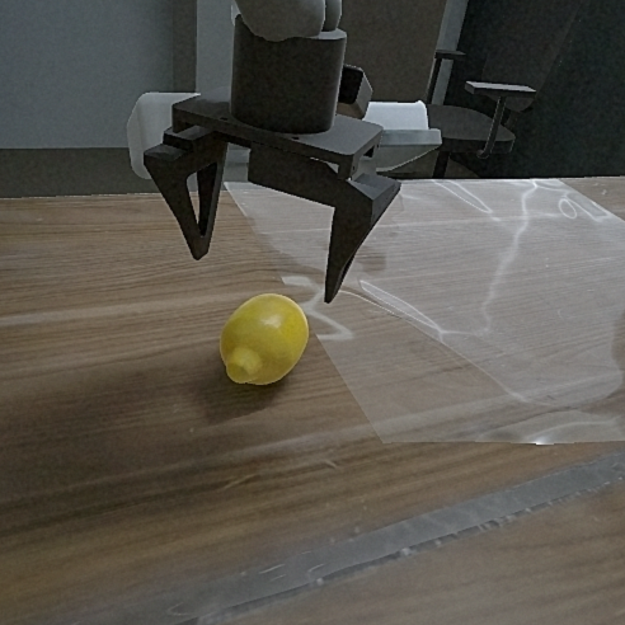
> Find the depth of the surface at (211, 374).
427 mm
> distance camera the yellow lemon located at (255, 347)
388 mm
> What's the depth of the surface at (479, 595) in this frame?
307 mm
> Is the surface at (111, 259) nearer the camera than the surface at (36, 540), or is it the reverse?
the surface at (36, 540)
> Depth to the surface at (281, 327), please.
397 mm
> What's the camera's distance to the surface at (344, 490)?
354 mm
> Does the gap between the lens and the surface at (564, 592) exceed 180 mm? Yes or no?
yes
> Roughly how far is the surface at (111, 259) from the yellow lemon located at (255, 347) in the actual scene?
220 mm
